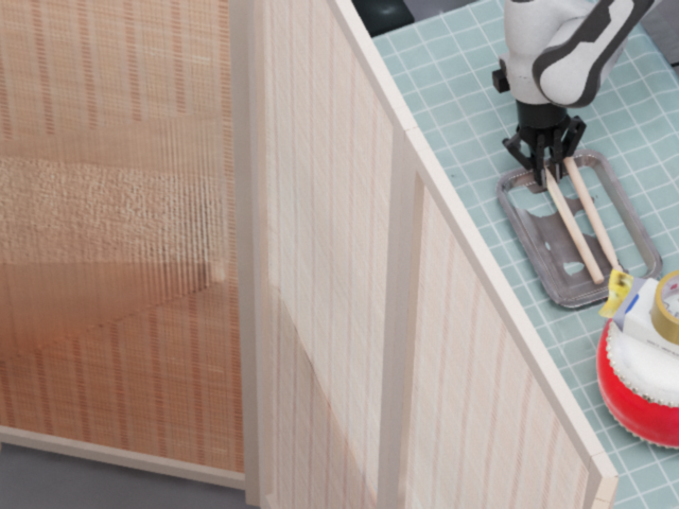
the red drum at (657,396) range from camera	13.4 feet
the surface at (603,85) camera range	14.9 feet
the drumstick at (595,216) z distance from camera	14.4 feet
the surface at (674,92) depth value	14.9 feet
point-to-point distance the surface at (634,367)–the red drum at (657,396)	0.2 feet
